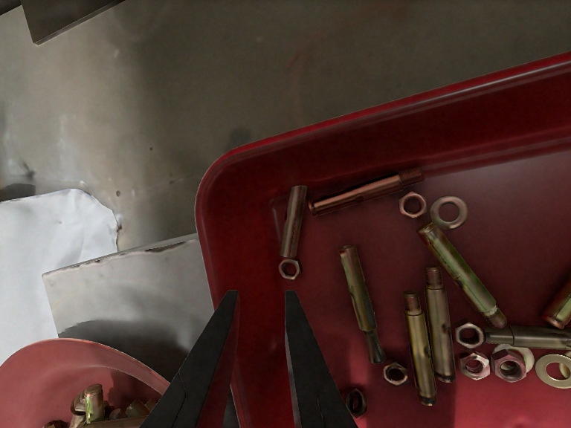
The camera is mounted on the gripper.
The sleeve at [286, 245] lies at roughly 6.1in from the camera.
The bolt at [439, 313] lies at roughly 5.4in from the camera.
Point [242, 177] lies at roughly 5.3in from the camera.
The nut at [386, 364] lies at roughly 6.0in from the camera.
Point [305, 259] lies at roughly 6.4in from the camera.
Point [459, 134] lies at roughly 4.5in from the camera.
